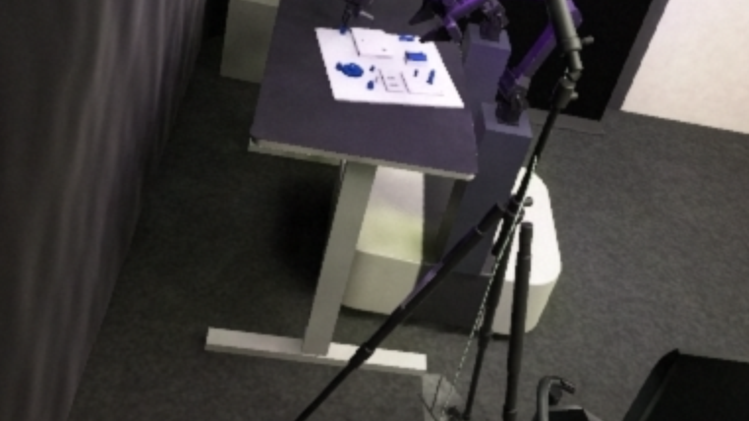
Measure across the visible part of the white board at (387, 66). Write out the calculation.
True size ≈ 37.9 cm
Opposite edges: (324, 63), (445, 70)
Size in the image = √((445 - 324)² + (70 - 63)²) = 121 px
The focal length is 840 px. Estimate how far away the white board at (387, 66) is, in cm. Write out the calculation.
Depth = focal length × true size / size in the image = 840 × 37.9 / 121 = 263.1 cm
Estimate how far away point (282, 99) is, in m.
2.257
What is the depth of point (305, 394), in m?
2.538
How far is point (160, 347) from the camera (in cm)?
254.6
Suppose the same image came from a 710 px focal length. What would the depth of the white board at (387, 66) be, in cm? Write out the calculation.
Depth = focal length × true size / size in the image = 710 × 37.9 / 121 = 222.4 cm
